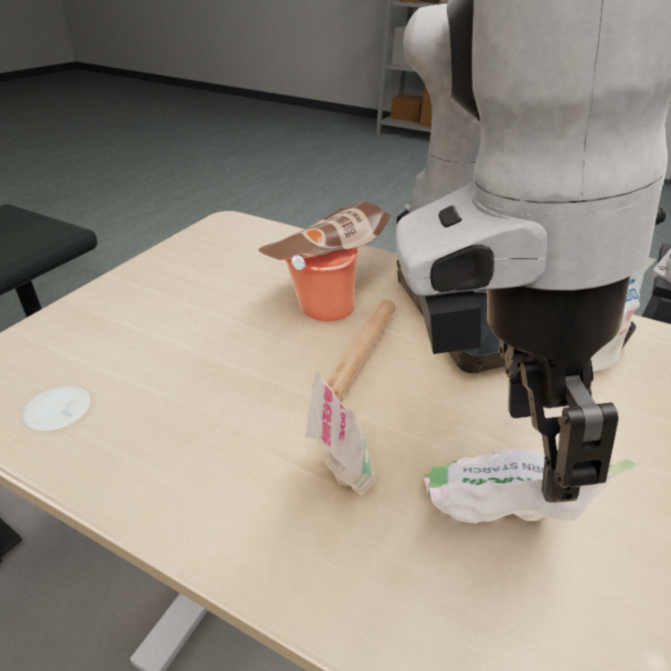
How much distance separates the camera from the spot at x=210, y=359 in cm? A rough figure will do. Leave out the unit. 70
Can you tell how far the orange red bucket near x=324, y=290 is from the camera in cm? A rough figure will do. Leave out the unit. 74
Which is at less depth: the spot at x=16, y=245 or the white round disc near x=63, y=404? white round disc near x=63, y=404
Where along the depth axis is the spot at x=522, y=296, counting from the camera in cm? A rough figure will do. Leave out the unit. 27
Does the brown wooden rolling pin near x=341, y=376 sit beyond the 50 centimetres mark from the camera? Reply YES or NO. YES.
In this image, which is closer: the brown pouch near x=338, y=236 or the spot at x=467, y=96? spot at x=467, y=96
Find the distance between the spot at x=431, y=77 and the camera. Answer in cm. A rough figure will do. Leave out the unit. 90
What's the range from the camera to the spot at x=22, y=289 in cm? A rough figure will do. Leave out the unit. 154
